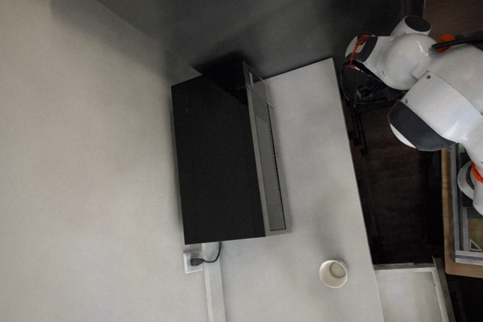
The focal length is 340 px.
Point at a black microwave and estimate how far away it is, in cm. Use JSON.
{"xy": [215, 133], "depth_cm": 120.0}
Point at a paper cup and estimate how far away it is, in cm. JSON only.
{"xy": [337, 273], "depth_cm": 121.4}
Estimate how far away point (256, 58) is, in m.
1.301
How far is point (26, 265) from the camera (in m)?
0.756
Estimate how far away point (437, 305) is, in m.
1.203
